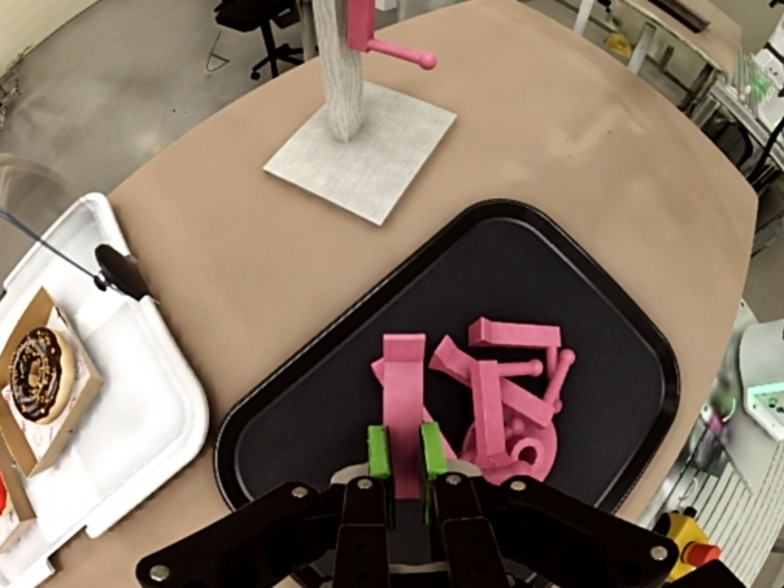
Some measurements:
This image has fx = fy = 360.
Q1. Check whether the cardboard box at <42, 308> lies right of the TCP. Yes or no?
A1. No

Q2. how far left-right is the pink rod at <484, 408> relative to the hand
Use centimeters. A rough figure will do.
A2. 5 right

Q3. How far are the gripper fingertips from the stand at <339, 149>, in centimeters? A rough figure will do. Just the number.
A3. 27

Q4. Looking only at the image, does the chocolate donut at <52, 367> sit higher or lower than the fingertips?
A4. Higher

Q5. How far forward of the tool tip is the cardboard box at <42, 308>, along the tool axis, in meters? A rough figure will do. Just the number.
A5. 0.10

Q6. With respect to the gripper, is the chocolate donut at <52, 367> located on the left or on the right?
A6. left

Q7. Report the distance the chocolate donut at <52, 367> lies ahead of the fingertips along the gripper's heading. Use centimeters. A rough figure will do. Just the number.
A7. 6

